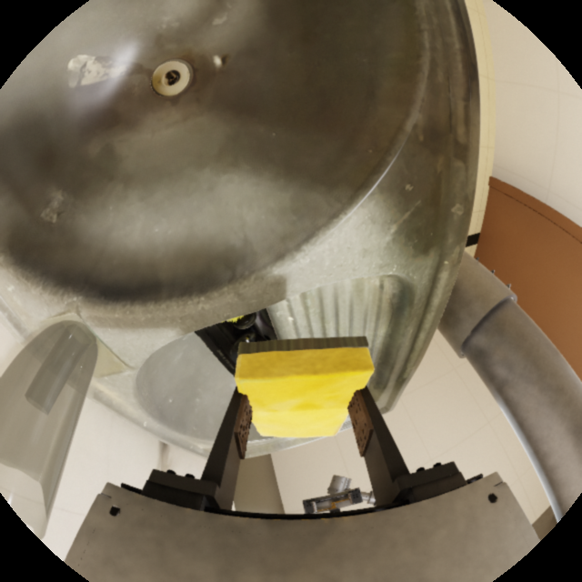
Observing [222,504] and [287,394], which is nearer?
[222,504]

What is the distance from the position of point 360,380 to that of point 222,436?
75mm

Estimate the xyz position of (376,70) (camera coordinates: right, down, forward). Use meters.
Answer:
(0.087, -0.225, 0.165)

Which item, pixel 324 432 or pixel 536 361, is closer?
pixel 324 432

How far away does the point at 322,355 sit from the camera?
12.3 cm

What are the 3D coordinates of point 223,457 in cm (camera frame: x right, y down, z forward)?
(-2.8, 6.9, 8.1)

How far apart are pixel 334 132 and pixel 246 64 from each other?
0.171 meters

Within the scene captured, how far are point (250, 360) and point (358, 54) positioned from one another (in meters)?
0.309

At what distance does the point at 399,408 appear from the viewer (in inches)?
61.02

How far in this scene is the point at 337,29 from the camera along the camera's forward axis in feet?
0.513

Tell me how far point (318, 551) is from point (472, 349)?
39.5 centimetres

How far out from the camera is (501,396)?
24.5cm

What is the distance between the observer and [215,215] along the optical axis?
285 millimetres

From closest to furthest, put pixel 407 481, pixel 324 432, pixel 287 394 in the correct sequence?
pixel 407 481, pixel 287 394, pixel 324 432

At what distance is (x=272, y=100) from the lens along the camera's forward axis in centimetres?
25.1

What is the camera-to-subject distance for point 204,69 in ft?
0.733

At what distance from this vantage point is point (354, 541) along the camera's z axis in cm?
4.2
